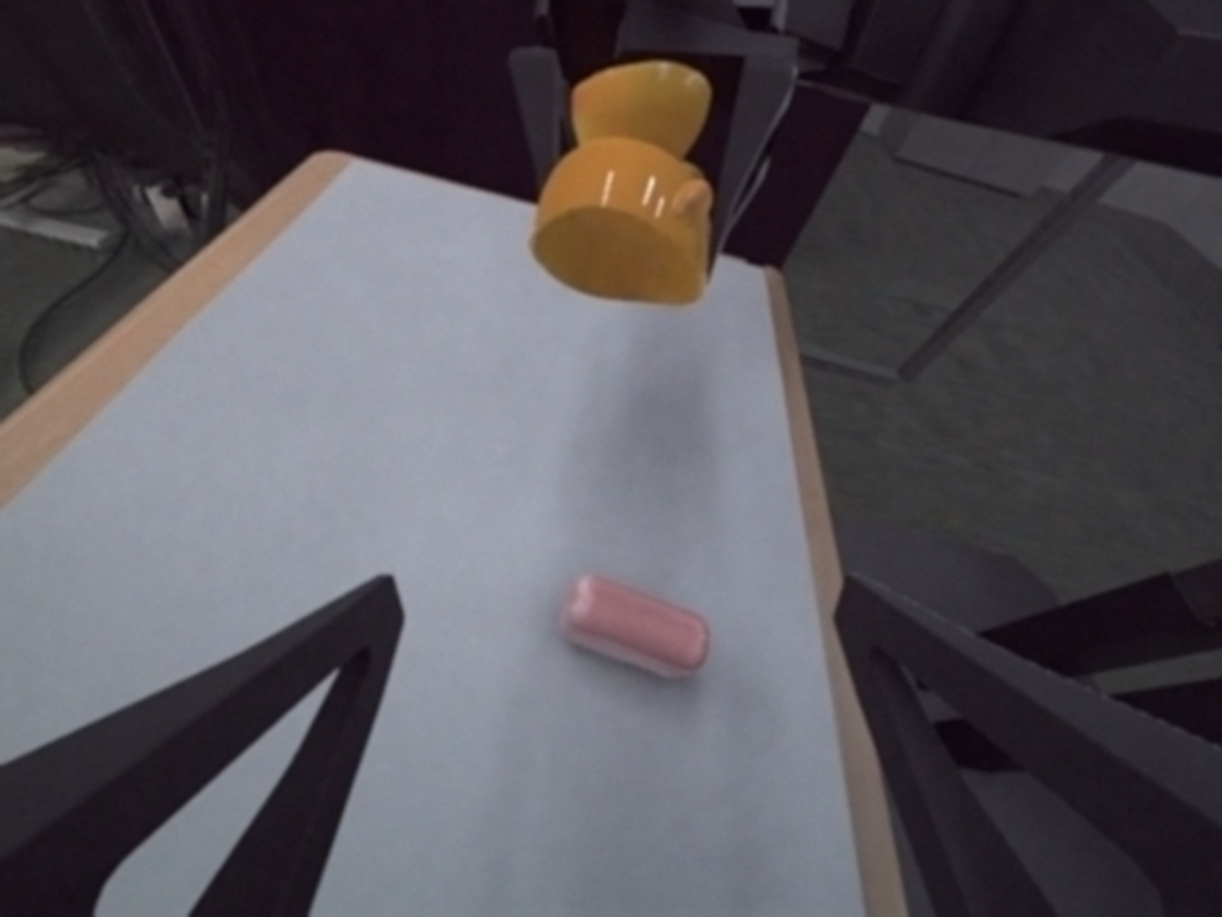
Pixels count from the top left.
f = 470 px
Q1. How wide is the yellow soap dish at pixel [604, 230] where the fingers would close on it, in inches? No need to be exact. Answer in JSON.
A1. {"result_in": 2}

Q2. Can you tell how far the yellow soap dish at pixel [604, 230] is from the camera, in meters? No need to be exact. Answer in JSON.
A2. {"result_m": 0.24}

